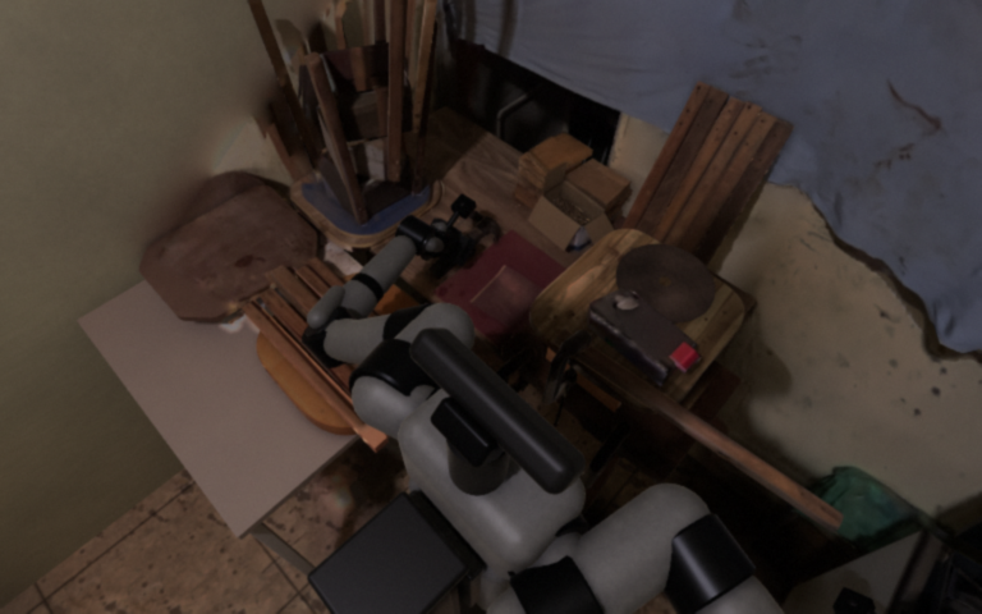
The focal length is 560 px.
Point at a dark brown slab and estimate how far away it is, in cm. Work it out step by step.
Position in the image: (198, 257)
Opposite edges: (160, 296), (300, 215)
Size in the image = √((300 − 160)² + (296 − 215)²) = 162 px
Actual size ≈ 35.2 cm
Depth = focal length × actual size ÷ size in the image = 560 × 35.2 ÷ 162 = 121.7 cm
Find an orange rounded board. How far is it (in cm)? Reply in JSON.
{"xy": [298, 386], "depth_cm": 111.6}
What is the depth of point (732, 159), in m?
1.066
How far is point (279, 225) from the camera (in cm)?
132.6
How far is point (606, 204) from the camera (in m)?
1.311
